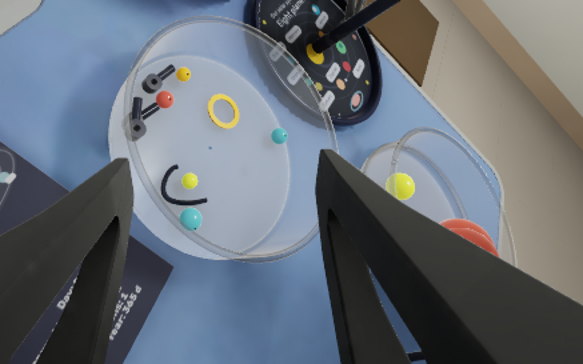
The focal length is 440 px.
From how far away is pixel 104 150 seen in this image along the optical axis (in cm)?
19.6

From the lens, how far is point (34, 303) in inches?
2.43

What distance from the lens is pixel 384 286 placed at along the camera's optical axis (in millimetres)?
74

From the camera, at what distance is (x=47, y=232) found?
68 mm

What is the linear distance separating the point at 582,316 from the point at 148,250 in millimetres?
173

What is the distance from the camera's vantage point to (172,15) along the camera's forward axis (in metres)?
0.240

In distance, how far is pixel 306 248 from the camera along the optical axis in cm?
26.8

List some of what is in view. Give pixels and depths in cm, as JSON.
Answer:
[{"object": "solar system model", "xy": [299, 28], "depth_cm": 31.2}]

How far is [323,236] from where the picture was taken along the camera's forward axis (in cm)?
11.1

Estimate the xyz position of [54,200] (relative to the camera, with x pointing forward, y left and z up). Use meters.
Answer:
(0.174, 0.102, -0.006)

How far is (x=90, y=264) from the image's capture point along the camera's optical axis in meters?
0.097

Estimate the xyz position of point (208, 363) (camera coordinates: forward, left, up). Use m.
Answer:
(0.212, 0.043, -0.077)
